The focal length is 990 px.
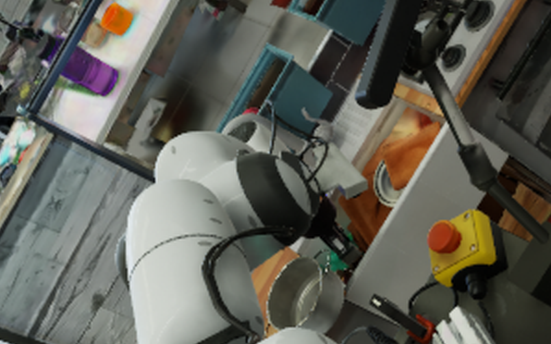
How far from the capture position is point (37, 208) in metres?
1.587

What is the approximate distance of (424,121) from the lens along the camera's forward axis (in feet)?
5.541

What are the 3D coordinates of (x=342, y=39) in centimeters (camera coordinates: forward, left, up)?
(177.8, -12.1, 23.5)

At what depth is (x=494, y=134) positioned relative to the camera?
1.667 m

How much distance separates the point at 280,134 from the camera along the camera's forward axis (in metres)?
1.689

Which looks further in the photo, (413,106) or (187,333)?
(413,106)

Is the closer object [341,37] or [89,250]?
[89,250]

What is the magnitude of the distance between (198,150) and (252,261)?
0.488 ft

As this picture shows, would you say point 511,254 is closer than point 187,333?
No

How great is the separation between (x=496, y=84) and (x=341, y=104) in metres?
0.314

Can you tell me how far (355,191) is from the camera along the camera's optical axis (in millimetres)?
1527

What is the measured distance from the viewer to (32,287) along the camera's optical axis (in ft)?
5.322

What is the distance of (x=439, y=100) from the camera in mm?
1093

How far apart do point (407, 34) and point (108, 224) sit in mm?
769

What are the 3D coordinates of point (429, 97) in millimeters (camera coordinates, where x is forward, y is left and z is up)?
(1640, -256, 124)

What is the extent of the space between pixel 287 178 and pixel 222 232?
0.447ft

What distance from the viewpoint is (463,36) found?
1.619 metres
